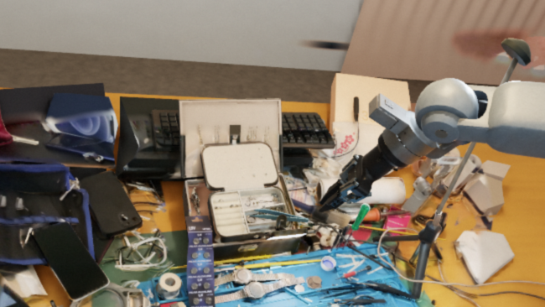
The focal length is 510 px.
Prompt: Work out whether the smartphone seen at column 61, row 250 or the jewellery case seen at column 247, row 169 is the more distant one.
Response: jewellery case

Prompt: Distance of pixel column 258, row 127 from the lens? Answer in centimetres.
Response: 111.7

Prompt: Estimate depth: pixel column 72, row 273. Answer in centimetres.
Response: 89.4

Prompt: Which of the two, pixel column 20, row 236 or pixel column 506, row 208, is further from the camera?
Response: pixel column 506, row 208

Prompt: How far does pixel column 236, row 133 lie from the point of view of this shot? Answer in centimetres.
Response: 110.0

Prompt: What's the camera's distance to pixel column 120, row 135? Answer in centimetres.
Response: 125.7

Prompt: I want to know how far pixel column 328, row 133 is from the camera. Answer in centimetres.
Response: 123.1

